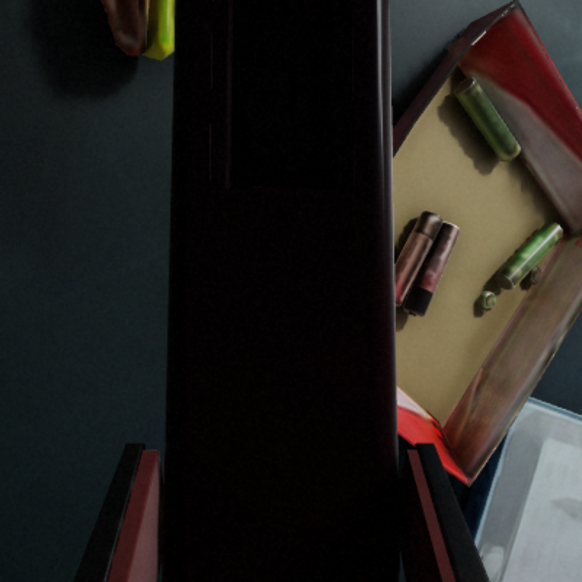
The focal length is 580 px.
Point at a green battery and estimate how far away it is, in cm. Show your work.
Position in the image: (498, 136)
Edge pixels: (461, 81), (512, 158)
Size in the image = √((512 − 461)² + (158 − 81)²) = 92 px
Real size ≈ 4.4 cm
Depth = focal length × real size ÷ size in the image = 580 × 4.4 ÷ 92 = 27.7 cm
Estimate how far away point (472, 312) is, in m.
0.288
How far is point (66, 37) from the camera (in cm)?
18.8
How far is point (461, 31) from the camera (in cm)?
26.4
